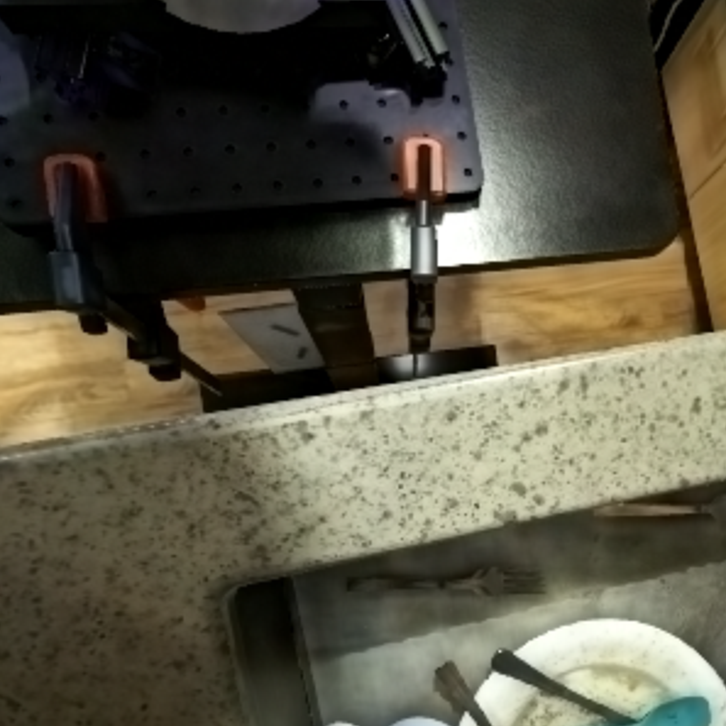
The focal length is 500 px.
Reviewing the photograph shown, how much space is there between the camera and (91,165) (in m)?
0.39

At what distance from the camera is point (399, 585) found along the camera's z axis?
39.2 centimetres

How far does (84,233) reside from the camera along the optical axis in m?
0.37

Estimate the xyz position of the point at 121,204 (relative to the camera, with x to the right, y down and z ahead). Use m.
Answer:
(-0.134, -0.081, 0.391)

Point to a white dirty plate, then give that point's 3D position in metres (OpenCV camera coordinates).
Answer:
[661, 663], at (0.265, 0.265, 0.338)

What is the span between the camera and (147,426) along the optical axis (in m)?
0.29

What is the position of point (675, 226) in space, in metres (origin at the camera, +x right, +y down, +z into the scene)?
(0.248, -0.098, 0.376)

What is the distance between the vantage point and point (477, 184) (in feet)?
1.25

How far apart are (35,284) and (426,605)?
35.2 centimetres

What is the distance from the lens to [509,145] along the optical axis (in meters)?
0.40

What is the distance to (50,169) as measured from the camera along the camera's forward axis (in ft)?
1.28

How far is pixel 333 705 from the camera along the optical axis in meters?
0.38

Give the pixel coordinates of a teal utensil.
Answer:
(693, 719)
